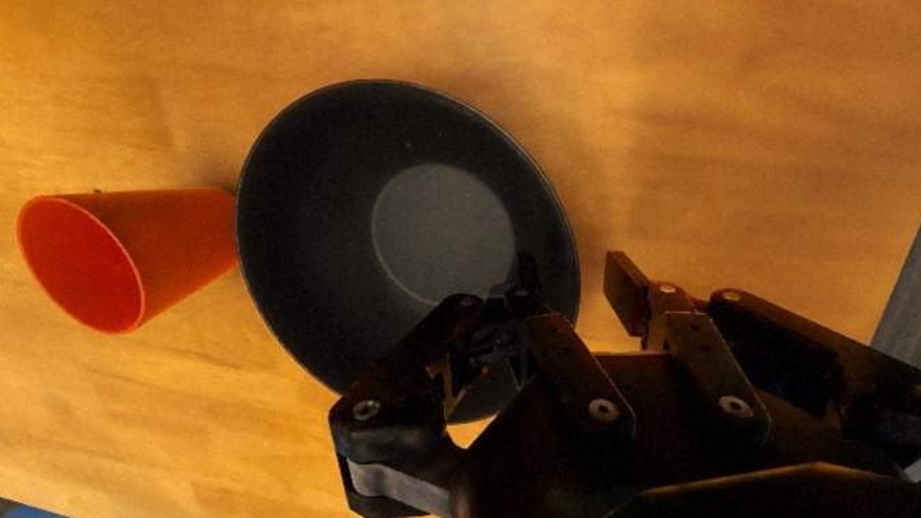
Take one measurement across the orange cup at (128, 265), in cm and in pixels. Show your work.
True size ≈ 7.5 cm
Endpoints: (124, 191), (132, 331)
Apparent size = √((132 - 124)² + (331 - 191)²) = 140 px
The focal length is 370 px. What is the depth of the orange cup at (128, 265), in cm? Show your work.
Depth = focal length × true size / apparent size = 370 × 7.5 / 140 = 19.8 cm
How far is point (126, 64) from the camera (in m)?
0.240
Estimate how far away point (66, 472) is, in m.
0.451
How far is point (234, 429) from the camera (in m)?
0.350
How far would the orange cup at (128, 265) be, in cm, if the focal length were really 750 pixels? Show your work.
Depth = focal length × true size / apparent size = 750 × 7.5 / 140 = 40.2 cm
